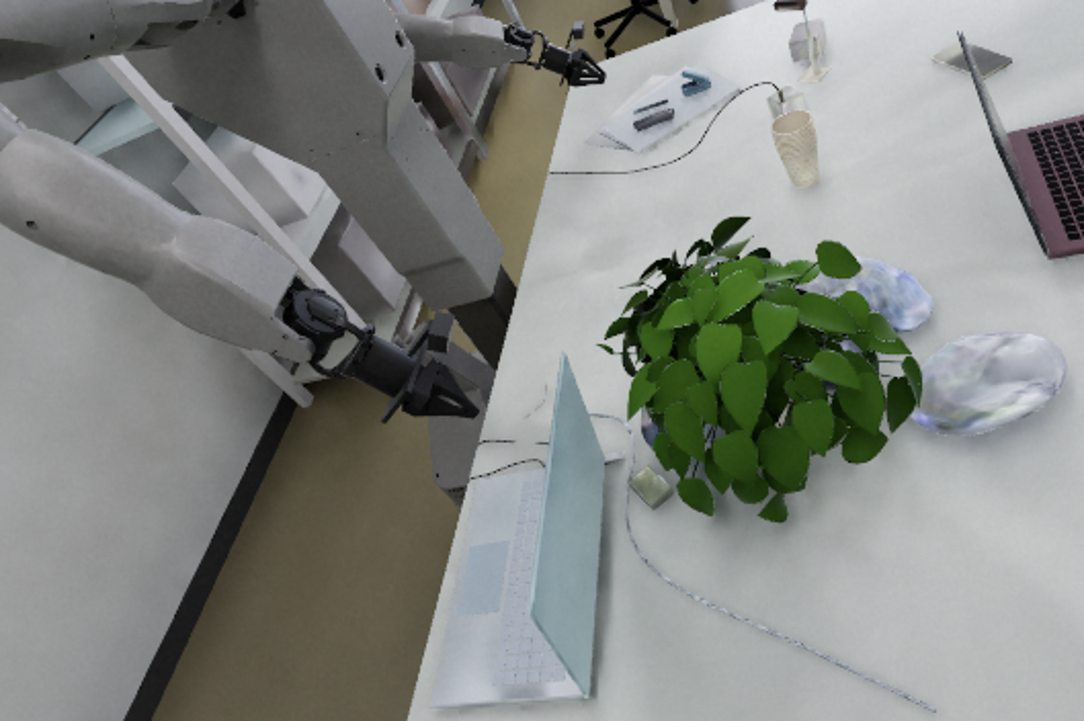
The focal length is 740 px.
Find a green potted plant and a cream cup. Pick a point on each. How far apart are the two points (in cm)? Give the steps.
Green potted plant: at (716, 371), depth ≈ 89.2 cm
Cream cup: at (796, 146), depth ≈ 136.2 cm
Offset in the image plane ≈ 47.1 cm
Depth offset = 136.2 - 89.2 = 47.0 cm
Straight-line distance = sqrt(offset in the image plane^2 + depth offset^2) = sqrt(47.1^2 + 47.0^2) = 66.5 cm
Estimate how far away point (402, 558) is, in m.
2.26
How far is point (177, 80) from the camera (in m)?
1.25
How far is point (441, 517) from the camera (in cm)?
230.5
